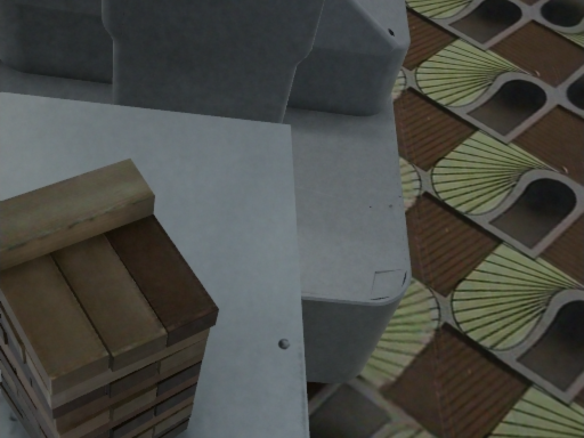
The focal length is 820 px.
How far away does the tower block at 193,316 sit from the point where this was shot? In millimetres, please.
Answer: 315 mm
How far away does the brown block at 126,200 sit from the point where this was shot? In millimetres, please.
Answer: 328 mm
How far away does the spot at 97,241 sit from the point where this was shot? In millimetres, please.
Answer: 328 mm
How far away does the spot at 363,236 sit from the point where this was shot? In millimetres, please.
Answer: 907 mm
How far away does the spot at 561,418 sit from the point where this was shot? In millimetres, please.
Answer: 1088 mm
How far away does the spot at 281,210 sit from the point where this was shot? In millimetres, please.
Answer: 538 mm
